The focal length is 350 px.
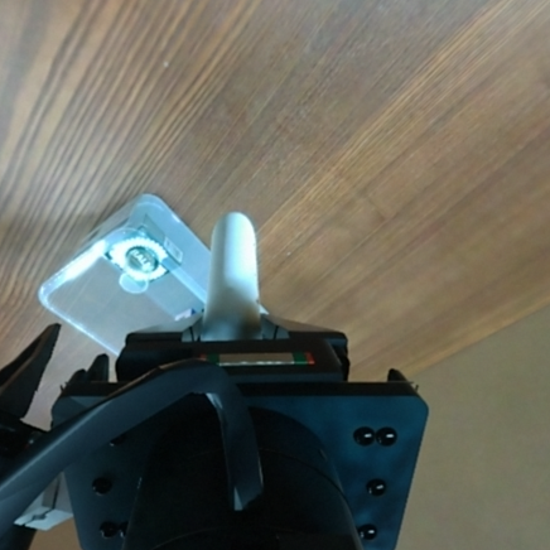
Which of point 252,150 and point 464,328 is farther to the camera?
point 464,328

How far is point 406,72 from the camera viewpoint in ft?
1.041

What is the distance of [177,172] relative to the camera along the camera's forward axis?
0.340 m

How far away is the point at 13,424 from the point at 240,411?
0.627 feet

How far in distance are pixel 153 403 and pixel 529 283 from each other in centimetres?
55.6

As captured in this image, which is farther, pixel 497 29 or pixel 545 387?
pixel 545 387

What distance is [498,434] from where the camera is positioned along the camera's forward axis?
49.0 centimetres

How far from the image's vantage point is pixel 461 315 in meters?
0.529

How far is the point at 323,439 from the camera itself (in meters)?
0.099

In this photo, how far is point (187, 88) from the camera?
0.971 ft

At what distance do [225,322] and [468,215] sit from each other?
0.362 m

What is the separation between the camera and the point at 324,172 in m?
0.363

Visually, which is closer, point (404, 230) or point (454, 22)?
point (454, 22)

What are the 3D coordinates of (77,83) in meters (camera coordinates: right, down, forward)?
(-0.171, -0.164, 0.279)

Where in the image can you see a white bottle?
(230, 288)

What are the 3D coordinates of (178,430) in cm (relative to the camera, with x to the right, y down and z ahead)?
(-2.6, 4.1, 8.9)

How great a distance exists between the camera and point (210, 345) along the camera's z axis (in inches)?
4.28

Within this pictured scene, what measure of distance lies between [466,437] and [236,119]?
50.3cm
